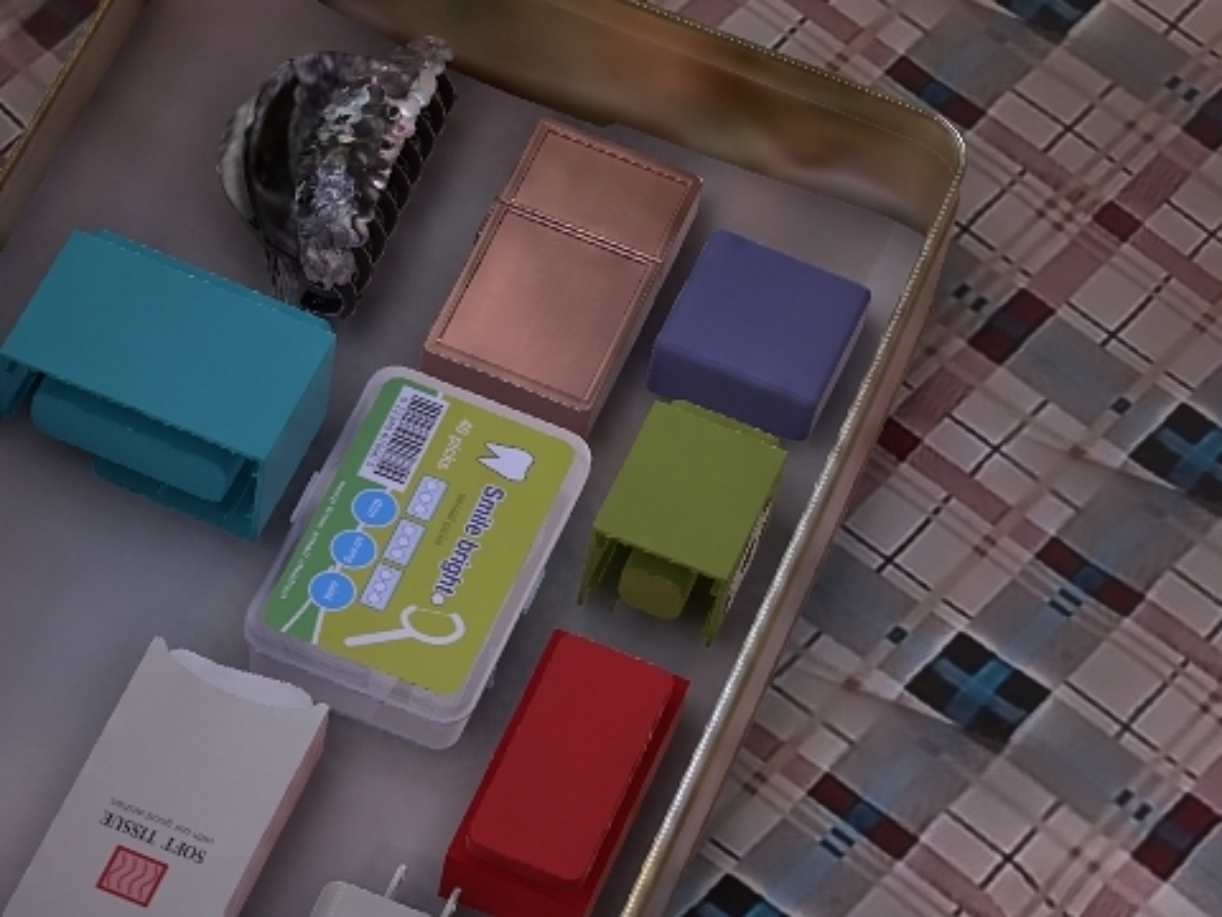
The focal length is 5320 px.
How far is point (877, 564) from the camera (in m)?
1.215
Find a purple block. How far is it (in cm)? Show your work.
Pixel: (754, 304)
Edges: (674, 305), (840, 372)
Apparent size = √((840 − 674)² + (372 − 305)²) = 179 px
Physical size ≈ 4.1 cm
Distance = focal length × physical size ÷ apparent size = 5320 × 4.1 ÷ 179 = 121.9 cm
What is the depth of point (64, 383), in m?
1.167
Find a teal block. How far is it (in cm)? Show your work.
Pixel: (199, 385)
Edges: (17, 318), (312, 440)
Apparent size = √((312 − 17)² + (440 − 318)²) = 319 px
Physical size ≈ 7.1 cm
Distance = focal length × physical size ÷ apparent size = 5320 × 7.1 ÷ 319 = 118.4 cm
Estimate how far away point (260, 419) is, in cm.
115.9
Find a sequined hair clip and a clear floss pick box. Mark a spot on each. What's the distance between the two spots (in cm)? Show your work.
Sequined hair clip: pixel (276, 171), depth ≈ 120.6 cm
Clear floss pick box: pixel (357, 556), depth ≈ 115.6 cm
Gap in the image plane ≈ 8.9 cm
Depth gap = 120.6 − 115.6 = 5.0 cm
Straight-line distance = √(gap in the image plane² + depth gap²) = √(8.9² + 5.0²) = 10.2 cm
